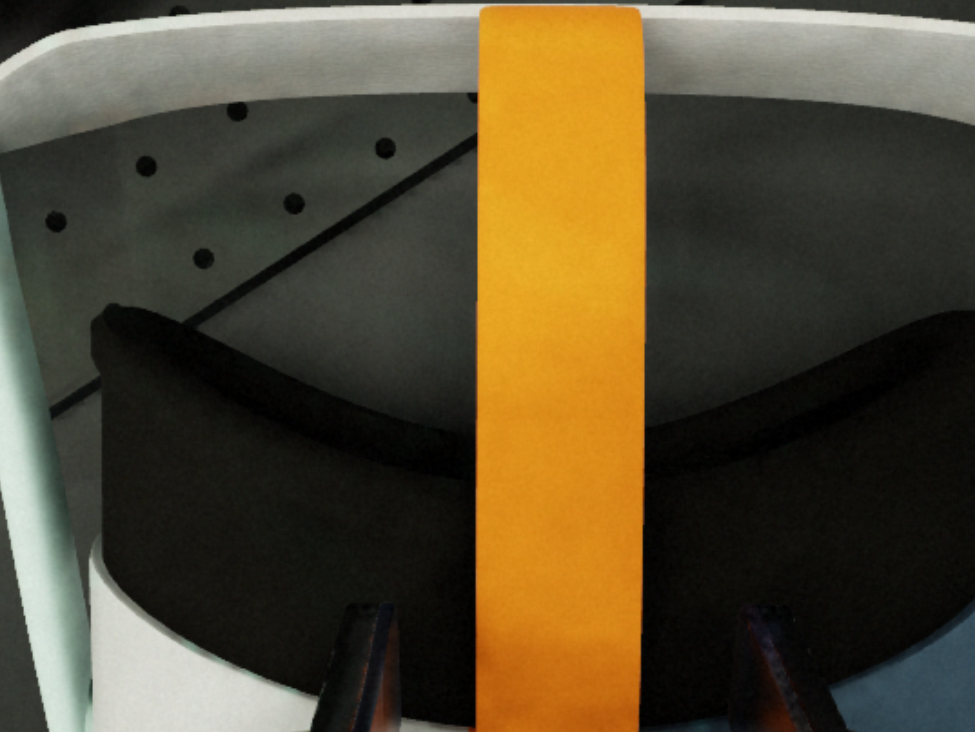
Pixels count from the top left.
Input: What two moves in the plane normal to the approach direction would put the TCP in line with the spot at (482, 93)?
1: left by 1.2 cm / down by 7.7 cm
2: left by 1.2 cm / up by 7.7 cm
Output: 2
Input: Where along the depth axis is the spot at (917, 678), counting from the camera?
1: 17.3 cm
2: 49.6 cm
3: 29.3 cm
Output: 1
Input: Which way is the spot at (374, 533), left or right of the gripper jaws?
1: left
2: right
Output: 1
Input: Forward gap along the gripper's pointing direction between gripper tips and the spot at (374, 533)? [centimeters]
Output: 1.9 cm.
